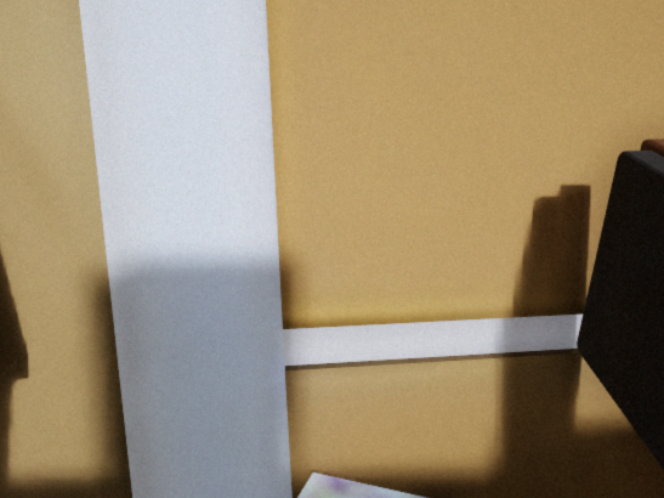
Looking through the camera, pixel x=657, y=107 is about 79 millimetres away.
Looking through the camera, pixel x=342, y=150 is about 78 millimetres away.
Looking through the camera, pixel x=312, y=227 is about 79 millimetres away.
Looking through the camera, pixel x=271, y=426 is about 87 millimetres away.
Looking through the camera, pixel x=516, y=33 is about 76 millimetres away.
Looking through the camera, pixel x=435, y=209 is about 80 millimetres away.
